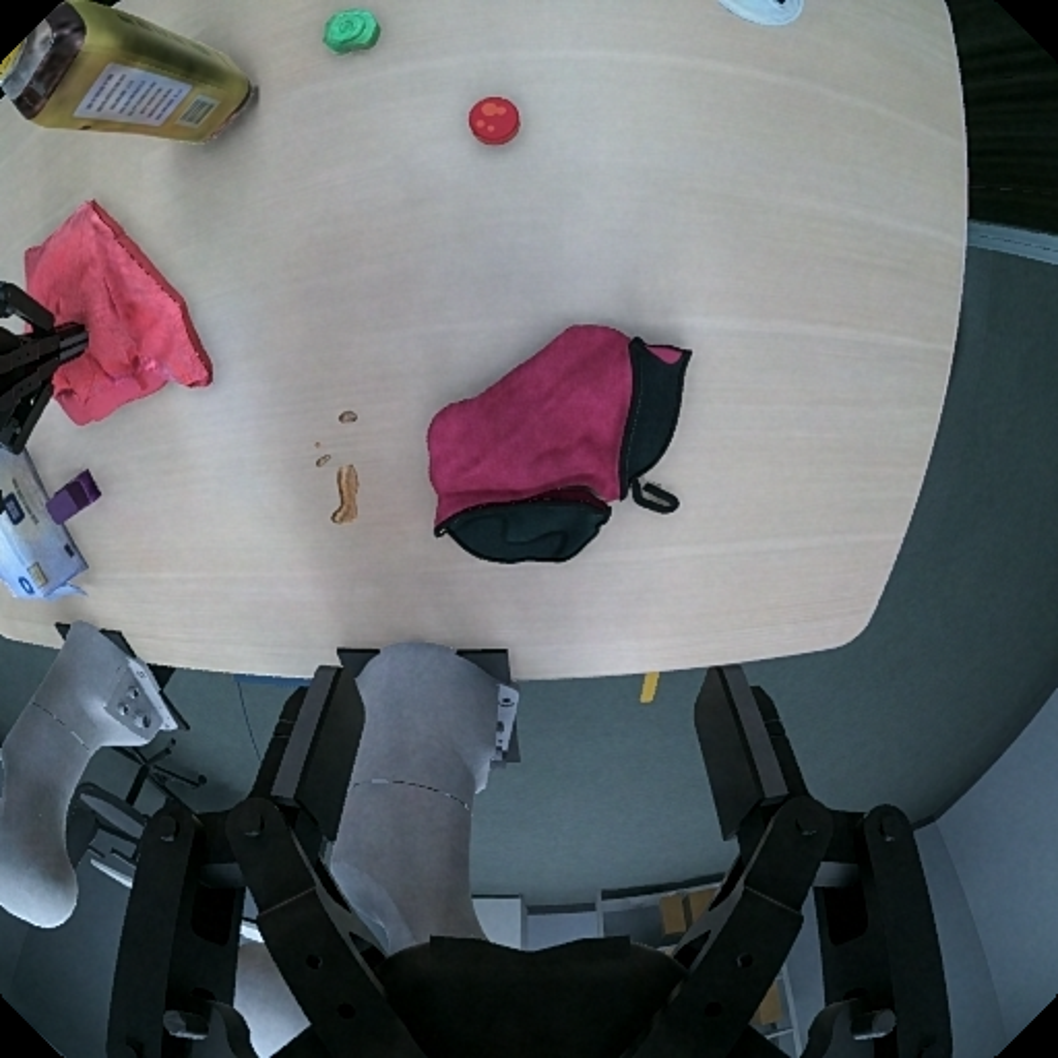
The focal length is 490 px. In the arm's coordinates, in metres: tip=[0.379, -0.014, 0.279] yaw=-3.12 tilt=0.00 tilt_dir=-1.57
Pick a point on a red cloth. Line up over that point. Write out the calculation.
Red cloth: pixel (116, 370)
Spot straight below the gripper: (529, 404)
Error right in the image ≈ -0.317 m
Error up in the image ≈ 0.052 m
Image right, in the arm's axes = (cos(yaw), sin(yaw)) = (cos(-3.12), sin(-3.12)) = (-1.000, -0.022)
Image up, in the arm's axes = (-sin(yaw), cos(yaw)) = (0.022, -1.000)
Move = error right * image right + error up * image up = -0.317 * (-1.000, -0.022) + 0.052 * (0.022, -1.000) = (0.318, -0.045) m
Target = tip + move = (0.379, -0.014) + (0.318, -0.045) = (0.697, -0.059) m
Distance to move = sqrt(0.318^2 + (-0.045)^2) = 0.321 m
Lined up before the move (within 0.02 m)? 0.321 >= 0.02, so no
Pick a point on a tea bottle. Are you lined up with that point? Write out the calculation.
Tea bottle: pixel (215, 87)
Spot straight below the gripper: (529, 404)
Error right in the image ≈ -0.179 m
Error up in the image ≈ 0.222 m
Image right, in the arm's axes = (cos(yaw), sin(yaw)) = (cos(-3.12), sin(-3.12)) = (-1.000, -0.022)
Image up, in the arm's axes = (-sin(yaw), cos(yaw)) = (0.022, -1.000)
Move = error right * image right + error up * image up = -0.179 * (-1.000, -0.022) + 0.222 * (0.022, -1.000) = (0.184, -0.218) m
Target = tip + move = (0.379, -0.014) + (0.184, -0.218) = (0.563, -0.232) m
Distance to move = sqrt(0.184^2 + (-0.218)^2) = 0.285 m
Lined up (within 0.02 m)? 0.285 >= 0.02, so no
